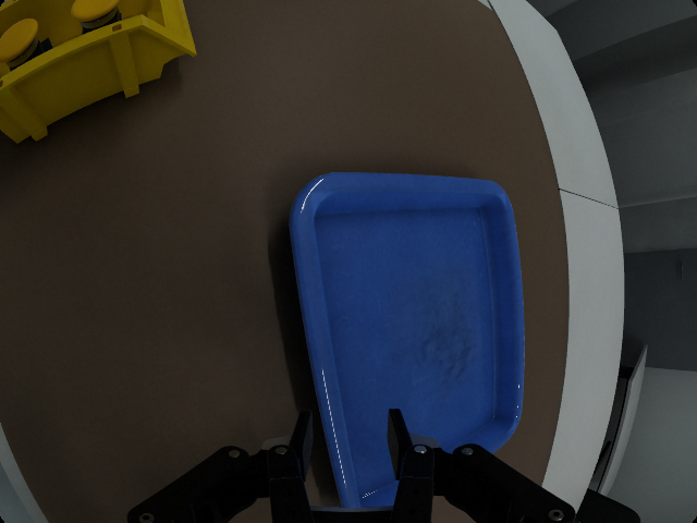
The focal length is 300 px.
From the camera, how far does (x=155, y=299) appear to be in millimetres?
180

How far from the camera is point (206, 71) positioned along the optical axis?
19.8 cm

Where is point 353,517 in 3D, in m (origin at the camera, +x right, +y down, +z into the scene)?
(0.002, 0.079, 0.068)

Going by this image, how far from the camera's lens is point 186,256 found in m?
0.192

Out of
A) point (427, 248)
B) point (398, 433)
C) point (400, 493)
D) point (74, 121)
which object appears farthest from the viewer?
point (427, 248)

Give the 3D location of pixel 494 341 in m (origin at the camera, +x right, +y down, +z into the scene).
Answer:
(0.181, 0.099, 0.329)

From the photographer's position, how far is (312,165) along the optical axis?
23.9 centimetres

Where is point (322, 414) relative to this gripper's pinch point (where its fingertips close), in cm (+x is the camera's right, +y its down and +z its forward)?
(-2.0, 2.2, 4.9)

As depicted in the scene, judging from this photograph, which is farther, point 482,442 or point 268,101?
point 482,442

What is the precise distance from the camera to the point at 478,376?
1.034 ft

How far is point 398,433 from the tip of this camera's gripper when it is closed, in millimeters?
38

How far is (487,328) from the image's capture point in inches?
12.73

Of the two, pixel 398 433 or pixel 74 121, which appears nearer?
pixel 398 433

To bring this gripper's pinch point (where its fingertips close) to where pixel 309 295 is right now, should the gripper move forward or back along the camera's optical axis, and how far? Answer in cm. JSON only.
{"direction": "forward", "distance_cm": 4.8}

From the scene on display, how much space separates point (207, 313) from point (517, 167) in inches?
17.61

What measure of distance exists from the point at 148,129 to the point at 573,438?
3.174ft

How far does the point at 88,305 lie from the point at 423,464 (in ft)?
0.749

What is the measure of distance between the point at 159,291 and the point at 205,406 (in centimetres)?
9.3

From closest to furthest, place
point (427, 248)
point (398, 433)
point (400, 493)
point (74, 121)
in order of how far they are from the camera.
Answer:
1. point (400, 493)
2. point (398, 433)
3. point (74, 121)
4. point (427, 248)

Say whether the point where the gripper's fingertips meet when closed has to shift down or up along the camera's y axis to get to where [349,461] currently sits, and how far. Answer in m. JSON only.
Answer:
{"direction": "down", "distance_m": 0.070}

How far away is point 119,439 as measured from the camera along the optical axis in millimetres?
153

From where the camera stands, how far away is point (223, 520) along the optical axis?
7.6 centimetres

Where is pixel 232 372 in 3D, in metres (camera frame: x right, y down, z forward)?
(-0.087, 0.083, 0.202)

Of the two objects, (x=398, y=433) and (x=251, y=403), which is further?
(x=251, y=403)

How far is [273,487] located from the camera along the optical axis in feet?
0.243

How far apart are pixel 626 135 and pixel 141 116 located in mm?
2029

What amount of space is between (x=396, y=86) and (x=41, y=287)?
383 mm
